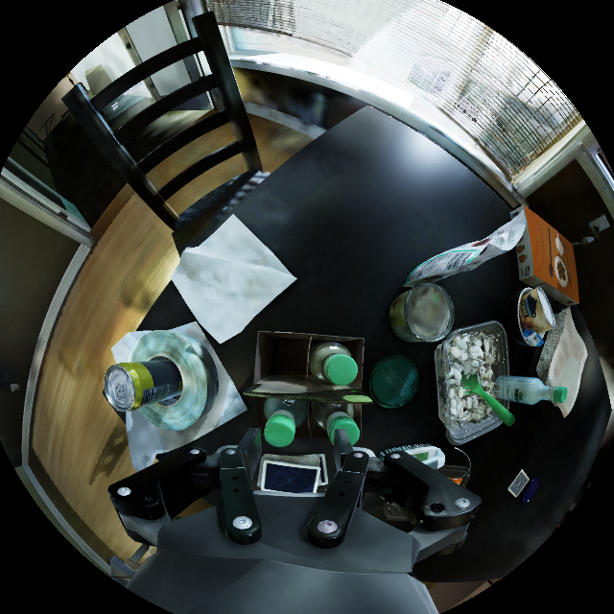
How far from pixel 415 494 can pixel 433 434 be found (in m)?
0.34

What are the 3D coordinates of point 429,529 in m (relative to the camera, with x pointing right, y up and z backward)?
(0.041, -0.075, -0.044)

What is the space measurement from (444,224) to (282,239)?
1.056 ft

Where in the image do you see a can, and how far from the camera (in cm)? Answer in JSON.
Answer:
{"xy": [130, 380], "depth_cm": 18.7}

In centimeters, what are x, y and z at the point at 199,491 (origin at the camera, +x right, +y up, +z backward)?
(-5.6, -9.6, -8.3)

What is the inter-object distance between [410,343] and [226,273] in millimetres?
316

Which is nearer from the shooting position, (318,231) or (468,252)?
(468,252)

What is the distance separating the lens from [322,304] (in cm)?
35.4

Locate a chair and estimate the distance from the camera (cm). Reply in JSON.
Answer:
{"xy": [196, 225], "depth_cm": 68.4}

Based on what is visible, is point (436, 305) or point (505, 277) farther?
point (505, 277)

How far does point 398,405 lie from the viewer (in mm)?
324

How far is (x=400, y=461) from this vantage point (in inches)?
3.37

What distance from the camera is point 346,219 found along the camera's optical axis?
0.38 m

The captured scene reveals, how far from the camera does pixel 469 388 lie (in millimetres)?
299

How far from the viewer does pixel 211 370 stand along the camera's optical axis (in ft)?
1.01

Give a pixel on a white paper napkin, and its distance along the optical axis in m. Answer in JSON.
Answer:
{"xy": [231, 285], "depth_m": 0.349}

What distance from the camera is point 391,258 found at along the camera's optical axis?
0.37 meters

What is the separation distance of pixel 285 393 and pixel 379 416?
22.1 centimetres

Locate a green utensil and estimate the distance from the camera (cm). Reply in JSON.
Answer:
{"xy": [468, 384], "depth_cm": 30.3}

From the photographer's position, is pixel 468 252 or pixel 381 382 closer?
pixel 468 252

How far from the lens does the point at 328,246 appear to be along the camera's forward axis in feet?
1.21
